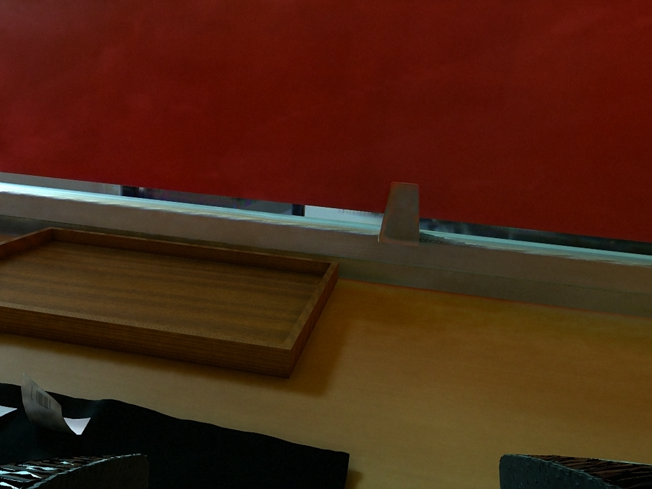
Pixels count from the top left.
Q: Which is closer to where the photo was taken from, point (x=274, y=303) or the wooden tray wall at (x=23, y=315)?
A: The wooden tray wall at (x=23, y=315)
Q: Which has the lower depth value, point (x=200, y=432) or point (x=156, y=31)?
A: Point (x=200, y=432)
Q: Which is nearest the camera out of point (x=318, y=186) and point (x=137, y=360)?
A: Point (x=137, y=360)
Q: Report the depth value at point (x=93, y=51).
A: 67.8 cm
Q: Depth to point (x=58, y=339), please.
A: 42.7 cm
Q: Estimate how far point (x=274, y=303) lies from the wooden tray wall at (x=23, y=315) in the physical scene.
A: 22.2 cm
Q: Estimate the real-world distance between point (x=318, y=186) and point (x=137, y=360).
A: 34.1 cm
